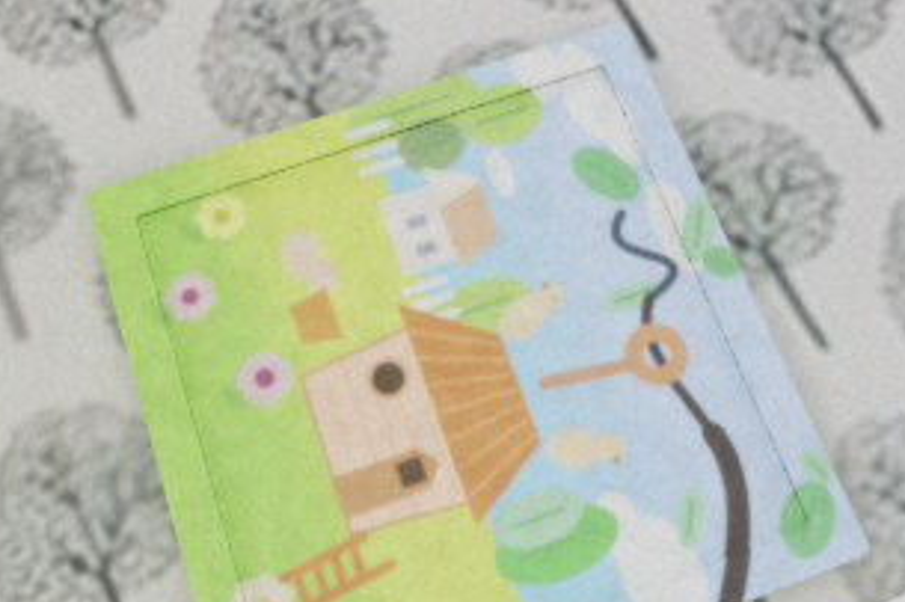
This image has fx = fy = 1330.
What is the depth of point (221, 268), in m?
0.328
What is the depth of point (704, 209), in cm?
33.5
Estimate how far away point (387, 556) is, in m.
0.302
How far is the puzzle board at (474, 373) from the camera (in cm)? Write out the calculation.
True size ~ 14.7 cm
Opposite edges: (166, 497), (738, 268)
Apparent size = sqrt((738 - 166)**2 + (497 - 268)**2) = 616 px
Distance = focal length * true size / apparent size = 1330 * 14.7 / 616 = 31.7 cm
